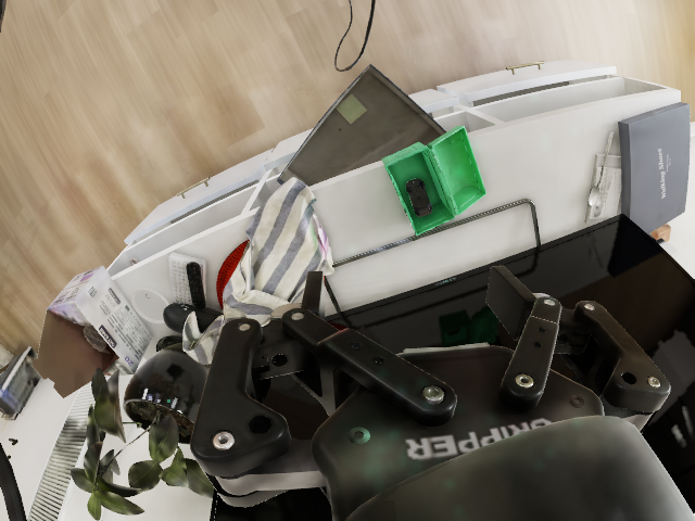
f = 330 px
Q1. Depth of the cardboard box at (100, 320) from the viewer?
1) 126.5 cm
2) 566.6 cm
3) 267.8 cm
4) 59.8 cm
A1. 4

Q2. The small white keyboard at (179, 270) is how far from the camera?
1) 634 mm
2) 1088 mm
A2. 1

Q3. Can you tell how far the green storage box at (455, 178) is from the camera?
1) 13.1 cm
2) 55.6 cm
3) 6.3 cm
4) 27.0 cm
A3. 2

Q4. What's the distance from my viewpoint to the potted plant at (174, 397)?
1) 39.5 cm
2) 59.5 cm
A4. 2

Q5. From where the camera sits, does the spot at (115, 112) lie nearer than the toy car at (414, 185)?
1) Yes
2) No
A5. 2

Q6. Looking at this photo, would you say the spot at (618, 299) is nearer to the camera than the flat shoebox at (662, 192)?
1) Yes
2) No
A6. 1

